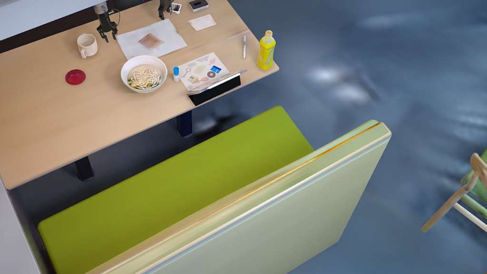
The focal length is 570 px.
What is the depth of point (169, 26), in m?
2.857
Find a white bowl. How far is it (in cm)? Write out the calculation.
Location: (151, 68)
Edges: (120, 74), (167, 74)
Size in pixels = 167 - 120 = 47 px
Actual size ≈ 20.6 cm
Depth = focal length * actual size / size in pixels = 570 * 20.6 / 47 = 249.8 cm
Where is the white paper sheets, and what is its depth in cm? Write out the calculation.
Location: (162, 30)
Edges: (122, 51), (178, 32)
Size in pixels = sqrt((178 - 122)^2 + (51 - 32)^2) = 59 px
Actual size ≈ 28.9 cm
Depth = focal length * actual size / size in pixels = 570 * 28.9 / 59 = 279.2 cm
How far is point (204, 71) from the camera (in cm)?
271.3
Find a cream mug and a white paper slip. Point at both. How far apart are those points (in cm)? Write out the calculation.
Cream mug: at (89, 47), depth ≈ 266.2 cm
White paper slip: at (206, 20), depth ≈ 289.7 cm
Gap across the image ≈ 55.7 cm
Depth gap = 289.7 - 266.2 = 23.5 cm
Distance = sqrt(gap across the image^2 + depth gap^2) = sqrt(55.7^2 + 23.5^2) = 60.5 cm
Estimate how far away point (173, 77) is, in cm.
266.2
